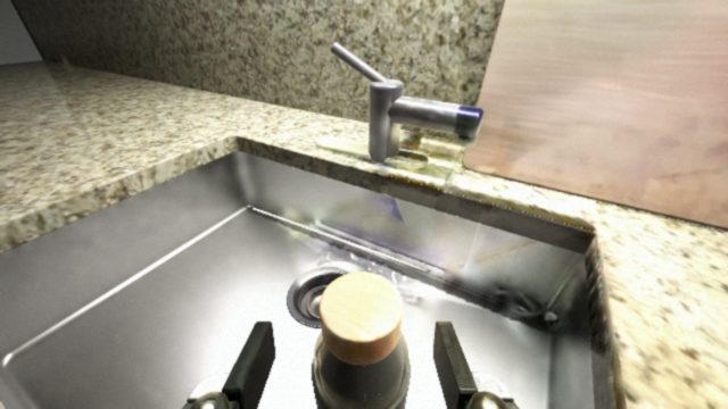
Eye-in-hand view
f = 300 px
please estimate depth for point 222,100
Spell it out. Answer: seventy-three centimetres
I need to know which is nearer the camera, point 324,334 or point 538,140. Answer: point 324,334
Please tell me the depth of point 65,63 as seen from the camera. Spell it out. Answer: one hundred fourteen centimetres
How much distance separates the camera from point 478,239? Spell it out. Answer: forty-one centimetres
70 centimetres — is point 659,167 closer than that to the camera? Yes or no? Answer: yes
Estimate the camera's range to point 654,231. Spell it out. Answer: thirty-one centimetres
